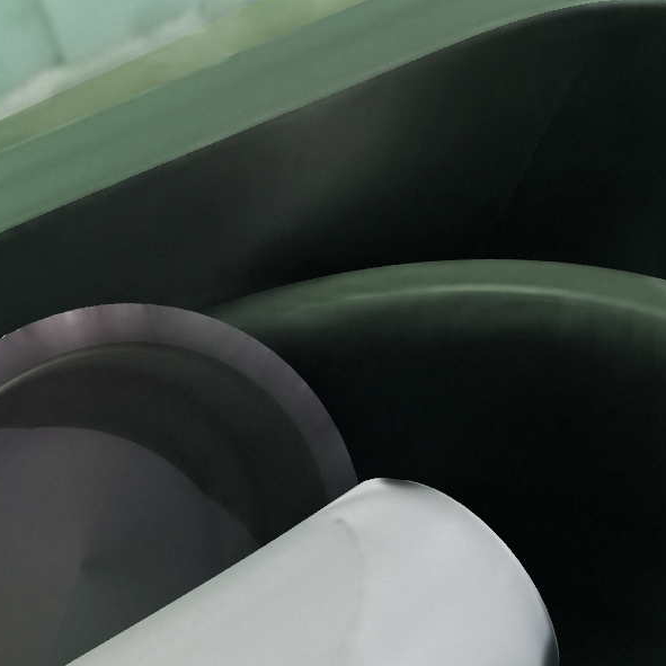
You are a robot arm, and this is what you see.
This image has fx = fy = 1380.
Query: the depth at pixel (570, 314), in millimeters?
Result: 399 mm
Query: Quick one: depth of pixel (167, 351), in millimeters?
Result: 394 mm
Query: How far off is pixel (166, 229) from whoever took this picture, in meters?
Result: 0.422 m
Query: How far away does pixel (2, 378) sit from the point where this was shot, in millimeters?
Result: 363 mm
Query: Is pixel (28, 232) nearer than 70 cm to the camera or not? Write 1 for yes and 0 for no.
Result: 1
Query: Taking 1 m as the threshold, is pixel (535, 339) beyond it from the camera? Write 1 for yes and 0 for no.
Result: 0
